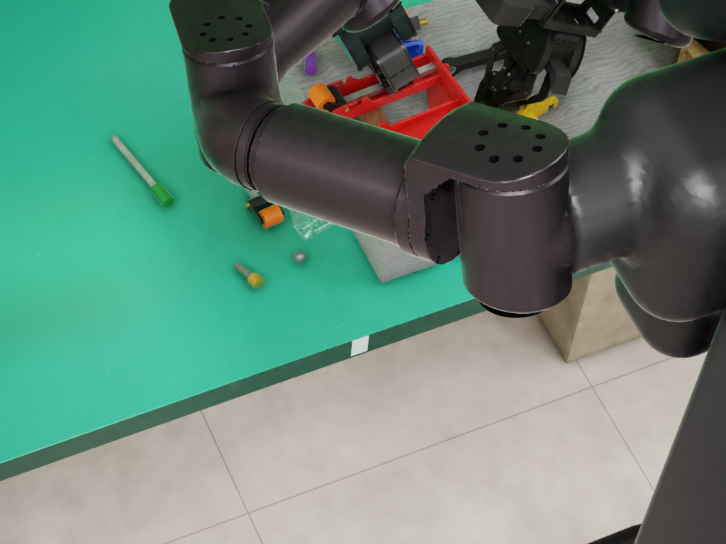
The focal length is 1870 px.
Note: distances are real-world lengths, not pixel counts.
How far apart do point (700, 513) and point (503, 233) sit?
0.40 meters

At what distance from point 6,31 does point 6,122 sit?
146 mm

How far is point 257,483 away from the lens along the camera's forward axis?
2.89m

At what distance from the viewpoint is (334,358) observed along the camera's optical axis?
2.09m

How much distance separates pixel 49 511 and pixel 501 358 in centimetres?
76.6

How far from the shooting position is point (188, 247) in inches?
84.05

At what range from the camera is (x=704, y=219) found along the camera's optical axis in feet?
4.52

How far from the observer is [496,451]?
2.95m

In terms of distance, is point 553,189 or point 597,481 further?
point 597,481

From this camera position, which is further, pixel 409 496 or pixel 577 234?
pixel 409 496

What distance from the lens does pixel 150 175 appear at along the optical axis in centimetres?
219.1

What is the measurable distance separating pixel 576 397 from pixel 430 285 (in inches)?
37.45

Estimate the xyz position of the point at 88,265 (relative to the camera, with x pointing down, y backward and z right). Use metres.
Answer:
(-0.007, -2.112, -0.309)

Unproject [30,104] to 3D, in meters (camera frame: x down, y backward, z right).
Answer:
(-0.201, -2.242, -0.397)

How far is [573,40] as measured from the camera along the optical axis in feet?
6.77

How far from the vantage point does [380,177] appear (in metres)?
1.44

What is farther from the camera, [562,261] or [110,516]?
[110,516]
